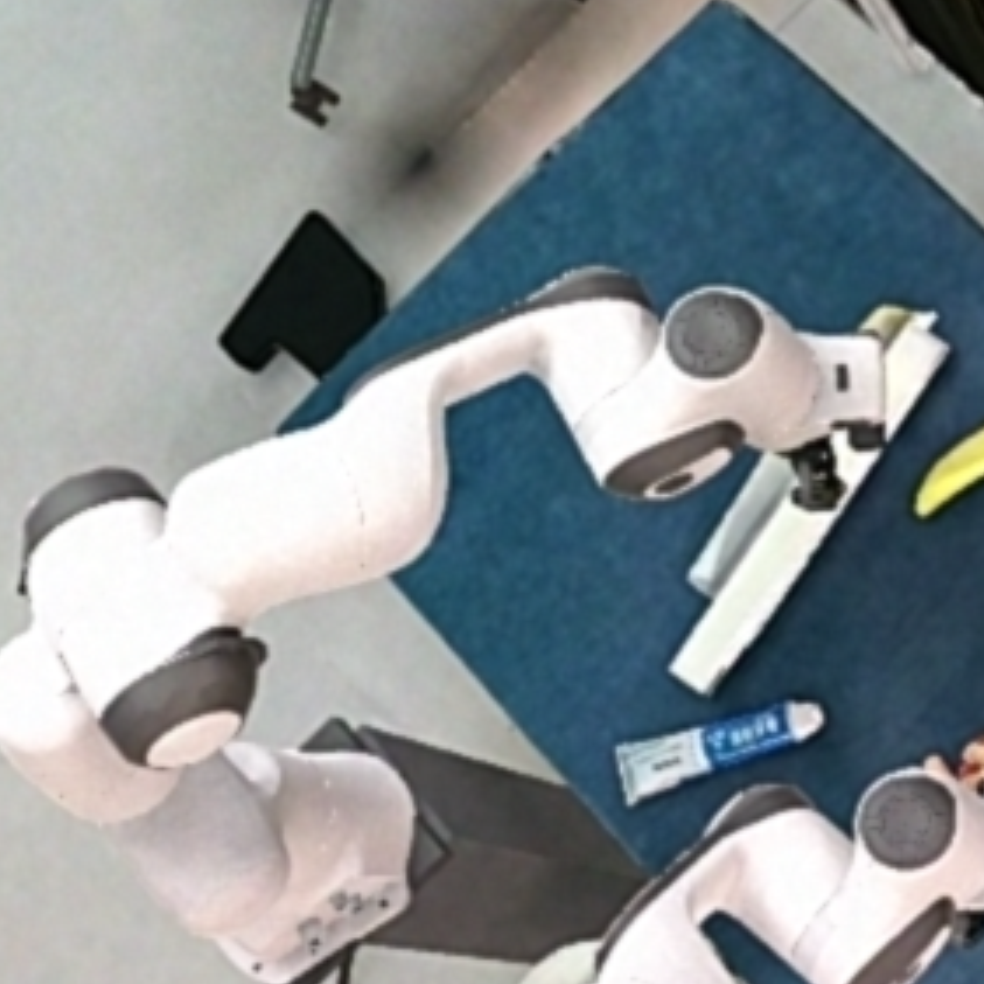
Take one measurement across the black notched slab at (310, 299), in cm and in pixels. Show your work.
Physical size ≈ 20.5 cm
Edge pixels: (243, 367), (358, 252)
Size in pixels = √((358 − 243)² + (367 − 252)²) = 163 px
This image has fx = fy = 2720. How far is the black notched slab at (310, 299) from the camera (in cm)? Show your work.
Depth = focal length × physical size / size in pixels = 2720 × 20.5 / 163 = 342.1 cm
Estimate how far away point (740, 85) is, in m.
2.53
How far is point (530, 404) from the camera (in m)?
2.52
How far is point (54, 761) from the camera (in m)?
1.88
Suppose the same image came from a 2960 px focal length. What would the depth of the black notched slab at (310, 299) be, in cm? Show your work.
Depth = focal length × physical size / size in pixels = 2960 × 20.5 / 163 = 372.3 cm
